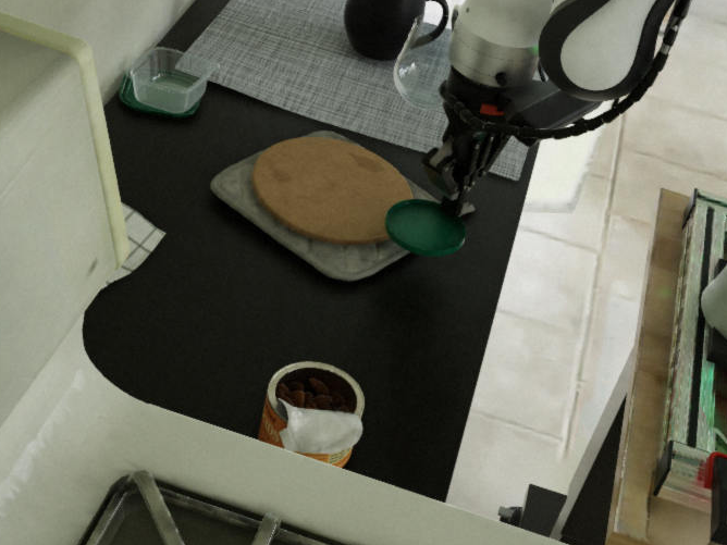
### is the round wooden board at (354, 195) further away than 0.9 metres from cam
Yes.

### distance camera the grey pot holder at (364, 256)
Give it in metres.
1.31 metres.

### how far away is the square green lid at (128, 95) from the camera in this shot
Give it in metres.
1.47 metres.

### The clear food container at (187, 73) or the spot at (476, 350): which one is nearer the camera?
The spot at (476, 350).

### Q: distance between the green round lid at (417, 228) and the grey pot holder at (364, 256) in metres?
0.06 metres.

